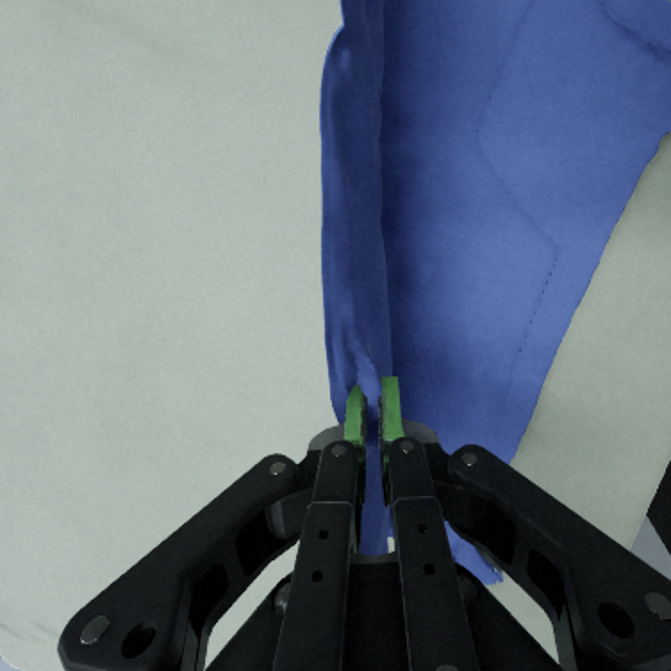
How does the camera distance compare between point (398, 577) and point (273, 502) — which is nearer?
point (398, 577)

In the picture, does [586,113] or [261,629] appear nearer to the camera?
[261,629]

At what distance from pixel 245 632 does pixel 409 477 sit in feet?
0.165

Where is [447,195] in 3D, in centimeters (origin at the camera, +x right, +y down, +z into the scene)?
(11.6, -14.2, 32.3)

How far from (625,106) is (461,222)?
0.161 meters

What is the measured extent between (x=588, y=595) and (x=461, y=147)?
0.333 metres

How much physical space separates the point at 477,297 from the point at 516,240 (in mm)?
68

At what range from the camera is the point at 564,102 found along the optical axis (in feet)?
0.863

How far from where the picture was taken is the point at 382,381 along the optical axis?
0.152m

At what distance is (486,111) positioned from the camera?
0.285 metres

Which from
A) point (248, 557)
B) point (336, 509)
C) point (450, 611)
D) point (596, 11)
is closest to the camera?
point (450, 611)

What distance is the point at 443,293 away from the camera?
1.184 ft

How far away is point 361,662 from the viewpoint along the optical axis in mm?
74

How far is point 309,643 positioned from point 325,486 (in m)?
0.037

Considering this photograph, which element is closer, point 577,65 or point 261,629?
point 261,629

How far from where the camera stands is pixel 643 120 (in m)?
0.248

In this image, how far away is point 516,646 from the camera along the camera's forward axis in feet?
0.232

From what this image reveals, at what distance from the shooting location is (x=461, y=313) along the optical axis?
36.2 cm

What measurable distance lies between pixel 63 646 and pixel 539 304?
0.373 m

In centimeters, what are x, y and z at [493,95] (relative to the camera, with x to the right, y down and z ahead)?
(14.6, -21.7, 27.9)

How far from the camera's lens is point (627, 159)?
26.1 cm

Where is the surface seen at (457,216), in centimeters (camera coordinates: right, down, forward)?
(12.8, -12.2, 32.7)

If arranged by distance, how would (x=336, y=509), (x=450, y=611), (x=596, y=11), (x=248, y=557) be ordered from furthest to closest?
(x=596, y=11) → (x=248, y=557) → (x=336, y=509) → (x=450, y=611)
